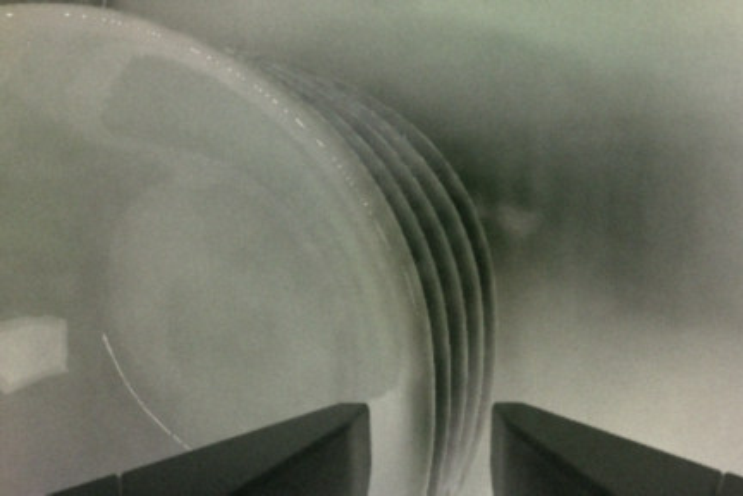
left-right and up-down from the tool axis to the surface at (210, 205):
48 millimetres left, 24 millimetres up
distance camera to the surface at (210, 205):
116 millimetres
